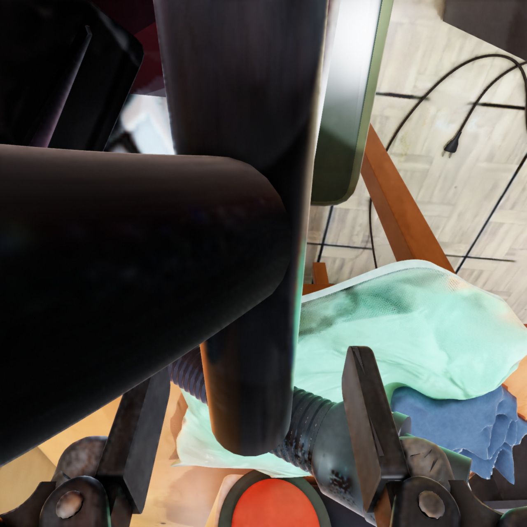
Give the lateral move that would center the gripper on point column 399, row 260. Report lengths in centimetres.
=> Right 17.4cm.
fingertips to point column 399, row 260, forward component along the approach axis only? Report lengths in centimetres.
=> Roughly 29.8cm.
How far should you strafe to line up with point column 289, row 485? Report lengths in centimetres.
=> Right 3.6cm.
Point column 191, row 462, relative to the gripper: left side or right side?
=> Left.
What's the along-axis gap between the gripper tips and point column 191, row 462? Report lengths in centimetres.
=> Roughly 12.5cm.
